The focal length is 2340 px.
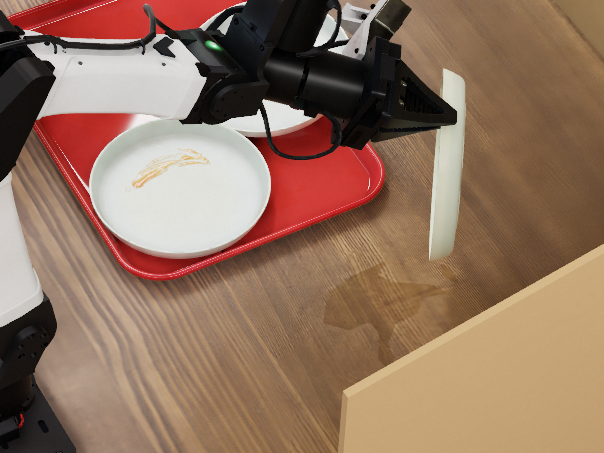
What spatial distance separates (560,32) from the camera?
8.412ft

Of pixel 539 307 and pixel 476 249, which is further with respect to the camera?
pixel 476 249

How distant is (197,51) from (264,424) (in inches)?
15.26

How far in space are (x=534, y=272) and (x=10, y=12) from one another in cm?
65.7

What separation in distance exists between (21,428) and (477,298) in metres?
0.474

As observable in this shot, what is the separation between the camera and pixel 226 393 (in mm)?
2237

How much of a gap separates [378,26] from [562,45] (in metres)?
0.468

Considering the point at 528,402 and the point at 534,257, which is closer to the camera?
the point at 528,402

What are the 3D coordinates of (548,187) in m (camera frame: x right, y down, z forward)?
(0.255, -0.040, 2.417)

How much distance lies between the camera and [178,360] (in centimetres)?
226.1

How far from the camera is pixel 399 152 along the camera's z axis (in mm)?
2444

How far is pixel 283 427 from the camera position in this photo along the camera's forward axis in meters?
2.213

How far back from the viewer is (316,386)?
7.366 ft

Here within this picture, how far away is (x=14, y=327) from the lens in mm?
2082

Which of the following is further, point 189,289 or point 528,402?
point 189,289

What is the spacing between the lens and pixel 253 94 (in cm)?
204.8

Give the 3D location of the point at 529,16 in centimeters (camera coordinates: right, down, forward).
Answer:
(25.1, -23.2, 257.9)
